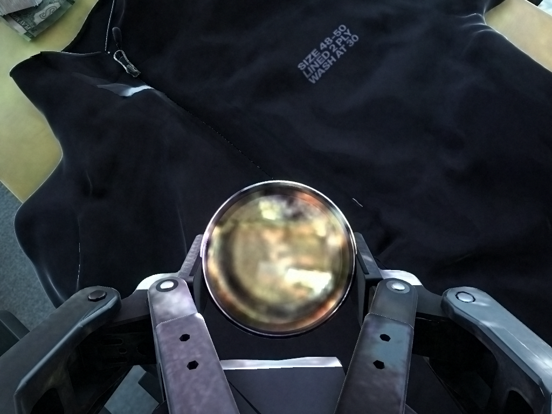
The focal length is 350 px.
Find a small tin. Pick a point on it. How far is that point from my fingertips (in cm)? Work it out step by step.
Where the fingertips would meet: pixel (279, 248), depth ~ 15.8 cm
Small tin: pixel (255, 243), depth ~ 13.4 cm
Forward = object depth - fingertip depth = 13.4 - 15.8 = -2.4 cm
Right of the fingertips ~ -1.0 cm
Down from the fingertips ~ -0.5 cm
Total distance = sqrt(forward**2 + right**2 + down**2) = sqrt((-2.4)**2 + (-1.0)**2 + (-0.5)**2) = 2.6 cm
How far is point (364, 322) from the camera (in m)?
0.087
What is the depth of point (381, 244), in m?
0.273
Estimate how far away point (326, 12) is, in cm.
30.3
